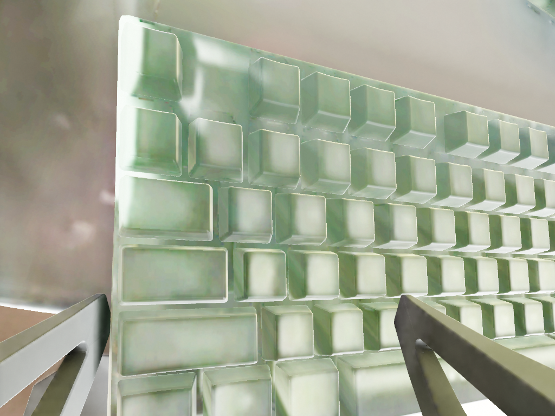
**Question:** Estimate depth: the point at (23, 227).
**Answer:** 101 mm.

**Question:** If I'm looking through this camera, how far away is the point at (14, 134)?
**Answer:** 103 mm.

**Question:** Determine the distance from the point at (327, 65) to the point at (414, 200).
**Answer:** 76 mm.

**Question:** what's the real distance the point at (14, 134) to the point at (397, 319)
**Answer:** 147 mm.

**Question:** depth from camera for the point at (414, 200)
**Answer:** 128 mm.

